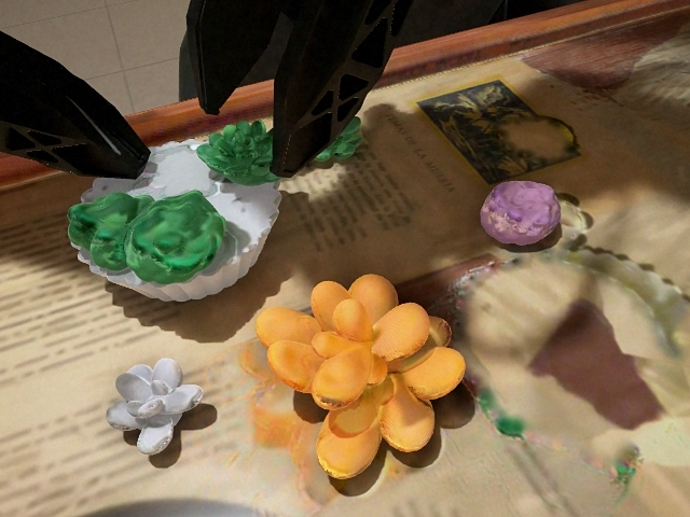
Measured from the camera, the green succulent at <251, 163> is 17.6 centimetres away.
The small white succulent at <160, 408> is at a depth of 14.5 centimetres.
Seen from the camera, the large orange succulent at <396, 345> lies at a depth of 14.4 centimetres.
Going straight from the small white succulent at <160, 408> to the green succulent at <251, 163> covers 7.9 centimetres.
